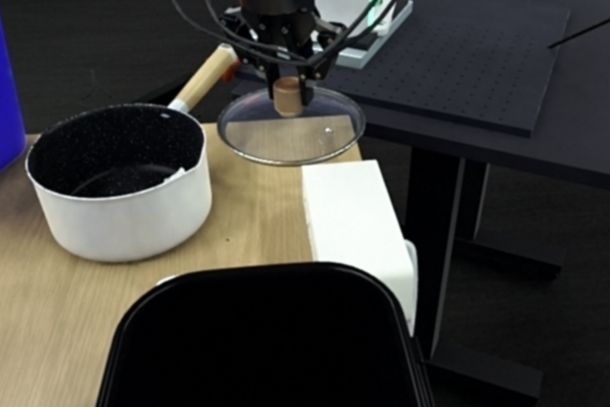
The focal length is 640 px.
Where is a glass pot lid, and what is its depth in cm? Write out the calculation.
Position in the image: (283, 142)
Edges: (216, 122), (365, 122)
Apparent size = 365 − 216 = 149 px
True size ≈ 17.1 cm
Distance from the camera = focal length × true size ÷ apparent size = 640 × 17.1 ÷ 149 = 73.4 cm
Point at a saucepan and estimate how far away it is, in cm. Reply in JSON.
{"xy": [76, 162], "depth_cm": 67.2}
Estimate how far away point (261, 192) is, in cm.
69.0
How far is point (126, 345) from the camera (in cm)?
26.8
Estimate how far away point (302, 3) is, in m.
0.604
